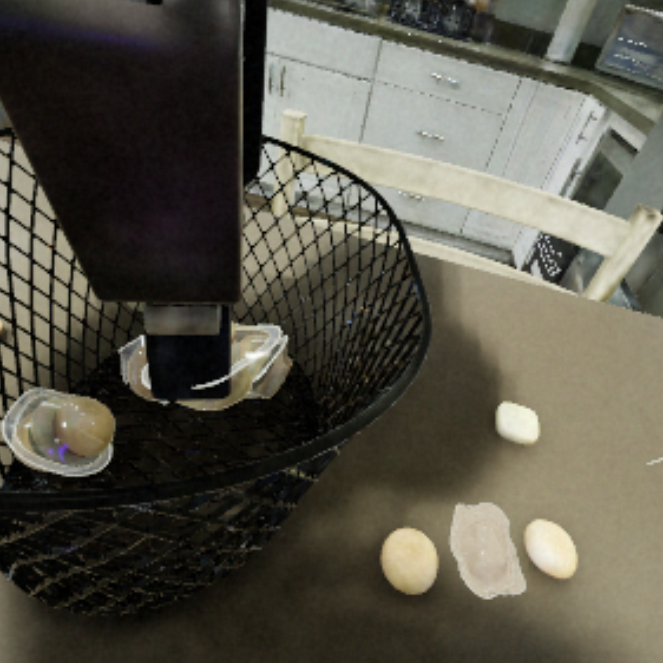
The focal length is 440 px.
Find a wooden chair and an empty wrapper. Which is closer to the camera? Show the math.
Wooden chair: pixel (614, 244), depth ≈ 51.7 cm
Empty wrapper: pixel (482, 534), depth ≈ 18.5 cm
Depths: 18.5 < 51.7
Closer: empty wrapper
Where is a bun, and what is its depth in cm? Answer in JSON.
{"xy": [541, 546], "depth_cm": 18.8}
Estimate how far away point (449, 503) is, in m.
0.207
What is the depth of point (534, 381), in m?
0.290
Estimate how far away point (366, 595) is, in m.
0.169
